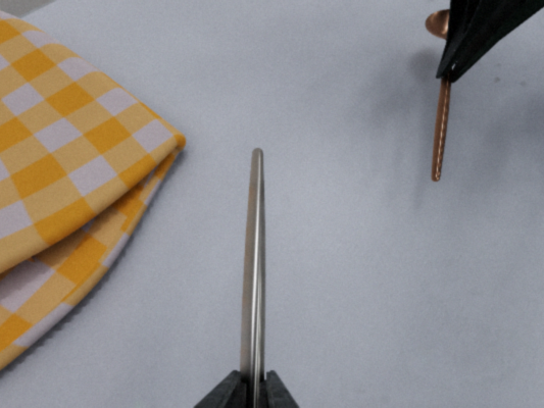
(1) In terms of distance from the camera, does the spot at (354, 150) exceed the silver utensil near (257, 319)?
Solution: yes
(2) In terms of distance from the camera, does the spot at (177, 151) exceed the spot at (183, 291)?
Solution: yes
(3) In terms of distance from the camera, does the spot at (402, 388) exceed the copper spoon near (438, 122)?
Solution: no
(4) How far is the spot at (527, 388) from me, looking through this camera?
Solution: Around 172 mm.
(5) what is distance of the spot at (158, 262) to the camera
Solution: The depth is 199 mm.
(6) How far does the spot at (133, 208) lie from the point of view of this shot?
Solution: About 202 mm.
